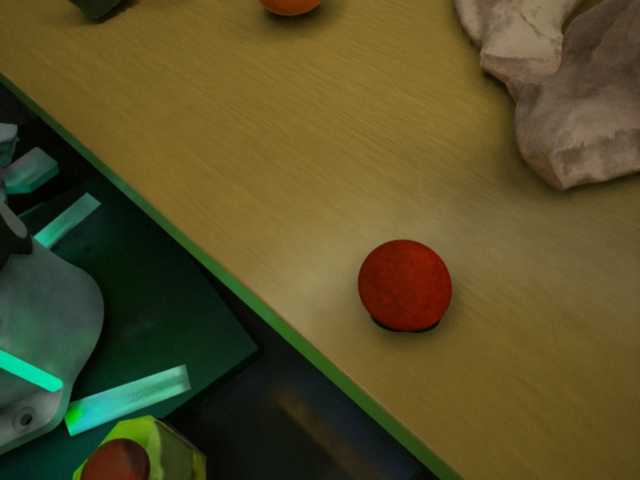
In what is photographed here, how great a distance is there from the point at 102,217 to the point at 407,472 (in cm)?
36.3

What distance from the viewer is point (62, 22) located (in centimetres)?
49.9

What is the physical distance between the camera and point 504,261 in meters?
0.276

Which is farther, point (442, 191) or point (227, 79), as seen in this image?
point (227, 79)

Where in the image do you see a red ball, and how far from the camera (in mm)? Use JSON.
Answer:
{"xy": [410, 299], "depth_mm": 228}

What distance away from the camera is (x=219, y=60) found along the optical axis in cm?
42.8

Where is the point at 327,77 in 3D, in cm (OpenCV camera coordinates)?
(0.6, -13.1, 39.6)

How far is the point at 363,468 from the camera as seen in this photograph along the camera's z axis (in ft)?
1.115

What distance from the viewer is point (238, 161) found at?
34.8 centimetres

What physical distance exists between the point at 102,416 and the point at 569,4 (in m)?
0.473

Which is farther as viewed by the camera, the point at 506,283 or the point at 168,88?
the point at 168,88

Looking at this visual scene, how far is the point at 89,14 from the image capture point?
0.484 metres

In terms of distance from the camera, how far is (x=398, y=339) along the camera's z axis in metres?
0.255

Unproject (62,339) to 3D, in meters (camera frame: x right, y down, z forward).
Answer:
(-0.187, 0.072, 0.356)

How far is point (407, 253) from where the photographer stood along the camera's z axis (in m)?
0.231

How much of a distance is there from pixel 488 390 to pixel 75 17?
0.520 m

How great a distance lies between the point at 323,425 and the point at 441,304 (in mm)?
172

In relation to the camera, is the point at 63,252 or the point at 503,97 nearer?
the point at 503,97
